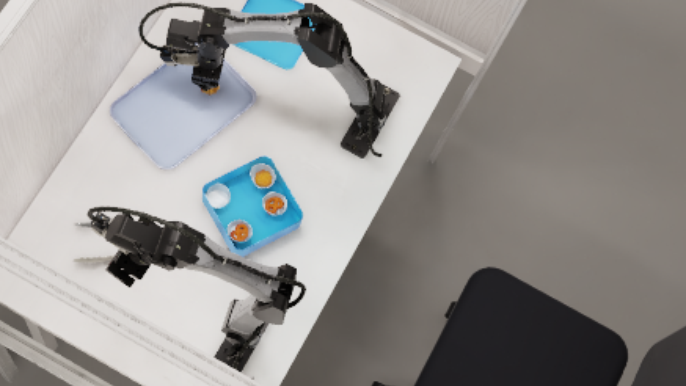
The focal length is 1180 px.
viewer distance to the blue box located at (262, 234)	9.1 ft.
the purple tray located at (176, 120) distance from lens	9.3 ft.
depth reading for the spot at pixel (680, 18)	13.2 ft.
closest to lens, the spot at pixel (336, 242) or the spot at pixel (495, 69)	The spot at pixel (336, 242).
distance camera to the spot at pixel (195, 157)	9.2 ft.
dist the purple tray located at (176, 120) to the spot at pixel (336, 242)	1.6 ft.
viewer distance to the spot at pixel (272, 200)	9.1 ft.
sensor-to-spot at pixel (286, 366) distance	8.7 ft.
